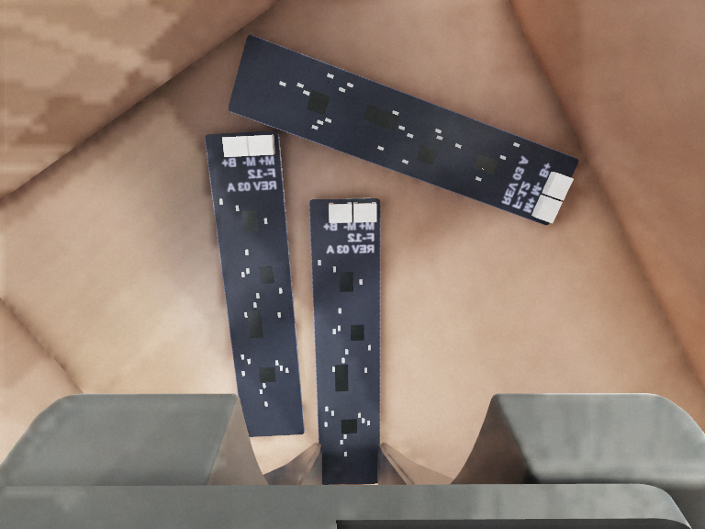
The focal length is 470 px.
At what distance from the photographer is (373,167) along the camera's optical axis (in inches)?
5.17

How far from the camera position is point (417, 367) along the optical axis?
0.148m

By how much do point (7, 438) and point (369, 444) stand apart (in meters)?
0.099

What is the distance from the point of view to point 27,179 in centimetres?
13.0

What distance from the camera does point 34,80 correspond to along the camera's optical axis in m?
0.083

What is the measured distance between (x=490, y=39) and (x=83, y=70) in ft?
0.313

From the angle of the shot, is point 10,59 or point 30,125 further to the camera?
point 30,125

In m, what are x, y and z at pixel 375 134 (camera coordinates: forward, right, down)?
(0.127, 0.006, -0.035)

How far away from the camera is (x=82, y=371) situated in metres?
0.147

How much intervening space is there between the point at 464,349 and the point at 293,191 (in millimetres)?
71

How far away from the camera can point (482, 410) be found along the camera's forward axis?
0.502 feet

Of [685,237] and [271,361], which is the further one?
[271,361]

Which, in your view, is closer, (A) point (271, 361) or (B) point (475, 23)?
(B) point (475, 23)

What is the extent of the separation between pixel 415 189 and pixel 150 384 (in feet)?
0.333

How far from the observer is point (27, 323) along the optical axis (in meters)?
0.143

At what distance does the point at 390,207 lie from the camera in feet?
0.441

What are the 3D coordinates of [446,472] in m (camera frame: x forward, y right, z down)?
(0.159, 0.032, 0.070)

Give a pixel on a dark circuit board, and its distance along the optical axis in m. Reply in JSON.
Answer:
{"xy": [339, 248], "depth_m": 0.135}
